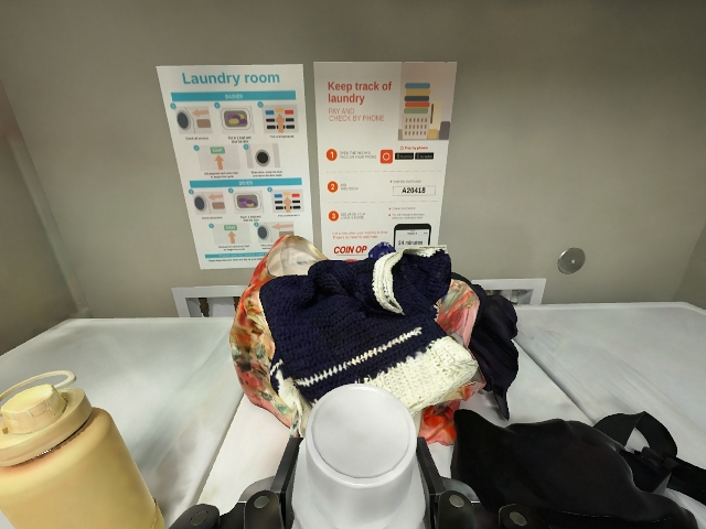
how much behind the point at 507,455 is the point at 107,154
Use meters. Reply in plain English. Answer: 0.447 meters behind.
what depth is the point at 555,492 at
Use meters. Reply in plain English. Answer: Around 0.336 meters.
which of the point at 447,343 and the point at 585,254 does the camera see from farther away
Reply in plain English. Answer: The point at 585,254 is the farther one.
